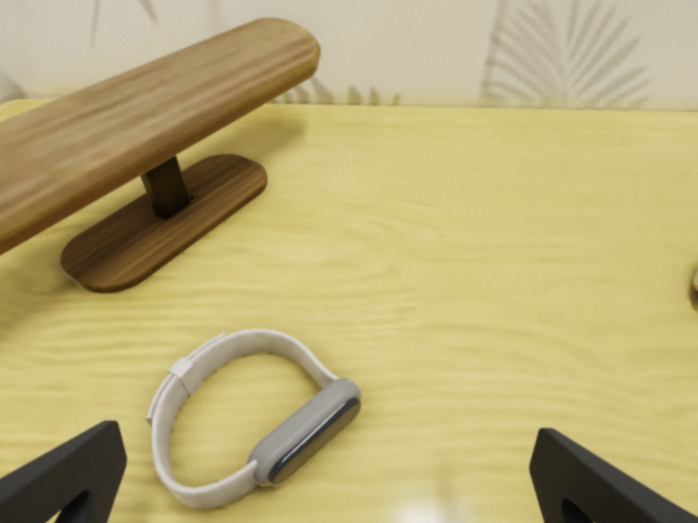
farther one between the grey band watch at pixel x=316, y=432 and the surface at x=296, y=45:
surface at x=296, y=45
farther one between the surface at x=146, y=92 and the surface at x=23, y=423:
surface at x=146, y=92
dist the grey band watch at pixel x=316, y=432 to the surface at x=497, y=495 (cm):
6.9
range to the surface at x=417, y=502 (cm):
15.1
